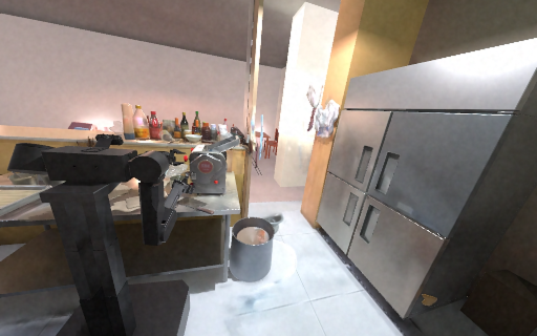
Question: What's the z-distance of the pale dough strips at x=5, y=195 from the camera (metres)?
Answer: 1.04

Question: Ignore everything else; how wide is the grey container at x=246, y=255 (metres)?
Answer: 0.38

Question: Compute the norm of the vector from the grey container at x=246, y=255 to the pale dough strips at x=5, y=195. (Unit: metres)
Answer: 1.60

